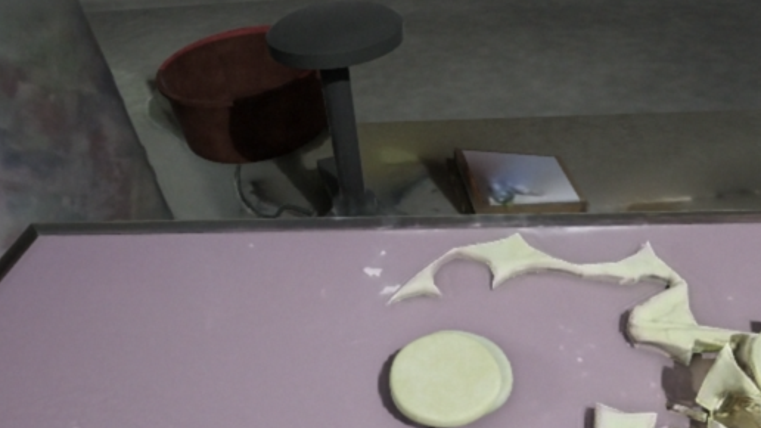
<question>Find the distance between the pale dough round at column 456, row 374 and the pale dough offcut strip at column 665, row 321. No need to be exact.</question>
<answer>0.16 meters</answer>
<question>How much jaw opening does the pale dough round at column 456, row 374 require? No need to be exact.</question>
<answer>0.07 meters</answer>
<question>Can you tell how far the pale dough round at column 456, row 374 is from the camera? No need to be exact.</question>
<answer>0.41 meters</answer>
